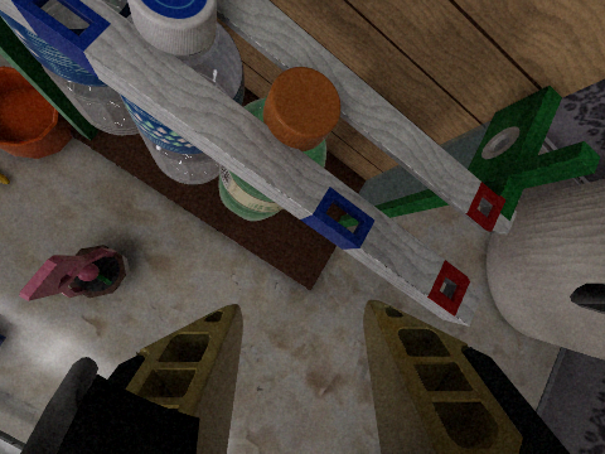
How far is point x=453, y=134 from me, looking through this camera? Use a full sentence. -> The scene depth at point x=453, y=134 is 25.4 cm.
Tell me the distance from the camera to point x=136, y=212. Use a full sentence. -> In this image, the depth of point x=136, y=212 is roughly 31.9 cm.
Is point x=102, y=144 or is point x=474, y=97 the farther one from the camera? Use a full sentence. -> Comparing how far point x=102, y=144 and point x=474, y=97 are from the camera, the farther is point x=102, y=144.
